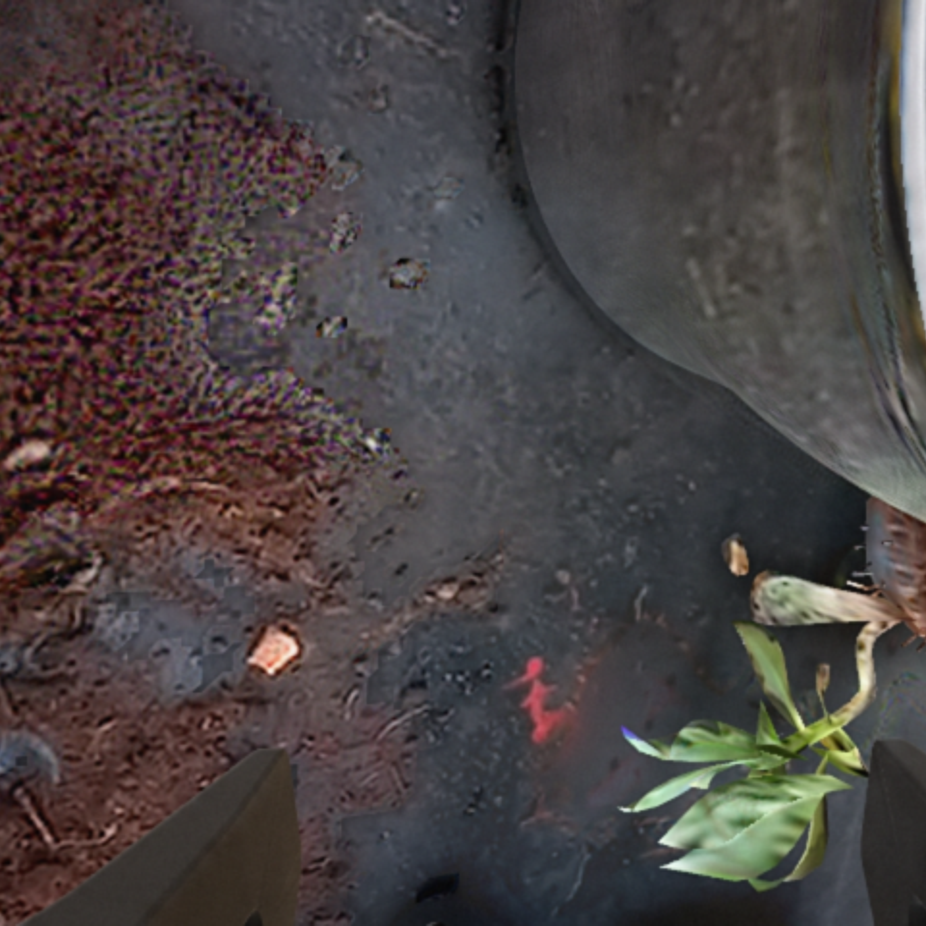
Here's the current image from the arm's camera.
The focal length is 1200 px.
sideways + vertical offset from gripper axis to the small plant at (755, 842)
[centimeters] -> 6.4 cm right / 19.9 cm down.
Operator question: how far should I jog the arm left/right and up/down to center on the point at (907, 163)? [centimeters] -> 4.3 cm right / 4.7 cm up.
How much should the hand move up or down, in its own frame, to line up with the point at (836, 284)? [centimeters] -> 1.9 cm up.
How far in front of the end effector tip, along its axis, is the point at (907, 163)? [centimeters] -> 6.4 cm.
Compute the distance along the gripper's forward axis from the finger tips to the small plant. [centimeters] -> 20.6 cm.
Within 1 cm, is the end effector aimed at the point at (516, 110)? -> Nope.
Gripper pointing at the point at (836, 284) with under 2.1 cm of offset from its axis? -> Nope.
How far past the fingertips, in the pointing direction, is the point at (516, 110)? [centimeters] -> 27.5 cm.
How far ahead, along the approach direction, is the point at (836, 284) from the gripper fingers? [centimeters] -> 10.3 cm.
